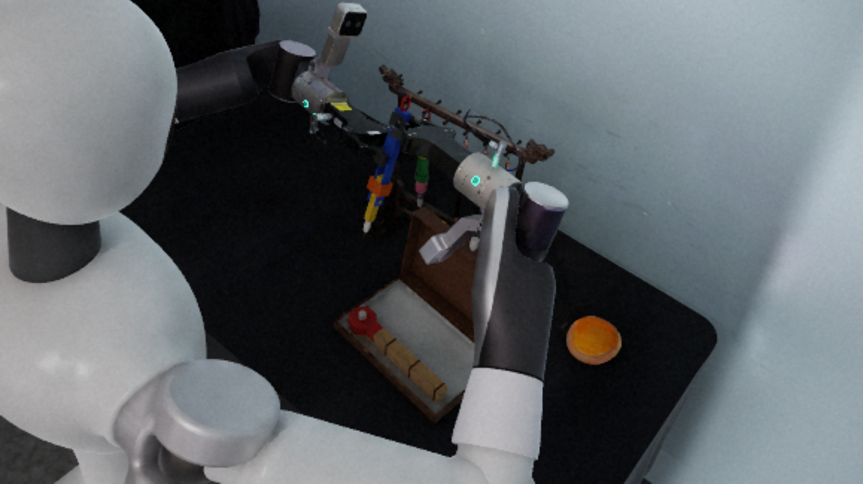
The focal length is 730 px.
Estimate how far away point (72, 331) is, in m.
0.663
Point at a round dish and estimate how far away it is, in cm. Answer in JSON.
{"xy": [593, 344], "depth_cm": 134.0}
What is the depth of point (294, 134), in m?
1.680
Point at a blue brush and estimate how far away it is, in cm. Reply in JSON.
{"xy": [383, 188], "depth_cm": 104.9}
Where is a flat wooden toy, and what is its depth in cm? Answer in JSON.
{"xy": [358, 322], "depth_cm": 128.6}
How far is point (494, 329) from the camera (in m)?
0.794
